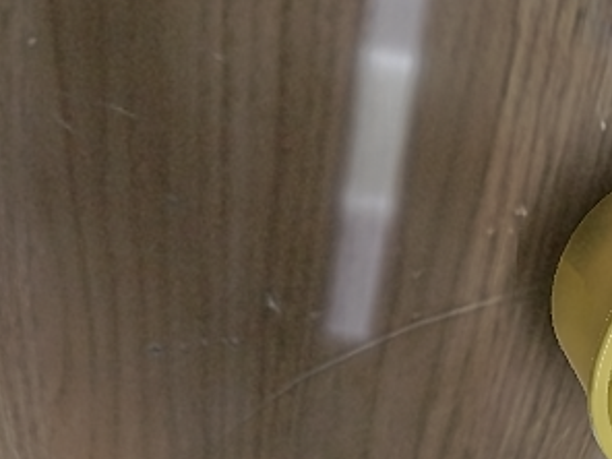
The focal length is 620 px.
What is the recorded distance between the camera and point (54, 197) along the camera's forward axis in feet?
0.519

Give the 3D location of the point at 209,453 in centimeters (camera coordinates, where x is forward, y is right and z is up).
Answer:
(19.0, -3.1, -7.2)

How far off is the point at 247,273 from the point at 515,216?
0.248 feet

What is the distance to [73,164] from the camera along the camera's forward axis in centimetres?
15.6

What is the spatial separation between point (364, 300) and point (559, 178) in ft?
0.212

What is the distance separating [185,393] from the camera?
18.1 centimetres

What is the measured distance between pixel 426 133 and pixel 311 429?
0.097 metres

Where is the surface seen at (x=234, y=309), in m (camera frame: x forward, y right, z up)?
(0.172, -0.020, -0.022)

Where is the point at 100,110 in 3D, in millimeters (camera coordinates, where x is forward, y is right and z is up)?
(151, -52, 31)

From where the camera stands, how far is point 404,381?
0.600ft

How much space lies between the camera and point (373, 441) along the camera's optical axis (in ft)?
0.625

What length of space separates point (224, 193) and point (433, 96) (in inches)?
2.32

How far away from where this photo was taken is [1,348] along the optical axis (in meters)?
0.173

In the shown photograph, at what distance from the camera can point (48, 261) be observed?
0.540 ft

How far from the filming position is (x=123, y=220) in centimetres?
16.2

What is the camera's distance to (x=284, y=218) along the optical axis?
163 mm
